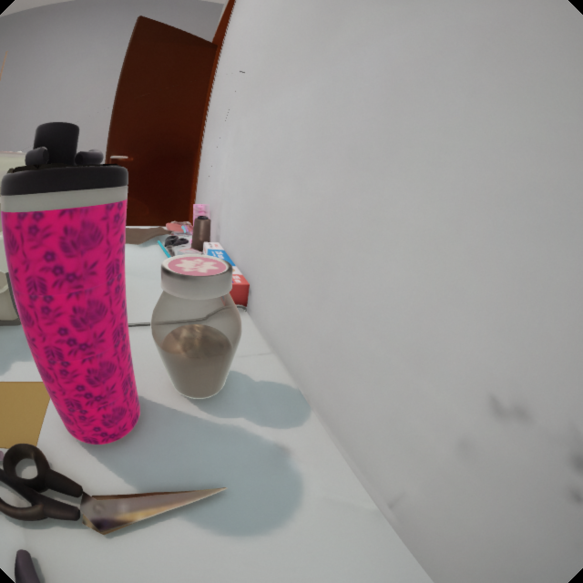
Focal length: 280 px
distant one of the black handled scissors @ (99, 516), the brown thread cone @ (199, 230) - The brown thread cone
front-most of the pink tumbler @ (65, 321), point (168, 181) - The pink tumbler @ (65, 321)
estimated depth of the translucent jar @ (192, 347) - 9.1 inches
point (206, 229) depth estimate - 28.5 inches
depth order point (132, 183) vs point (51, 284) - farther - Point (132, 183)
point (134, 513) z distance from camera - 5.4 inches
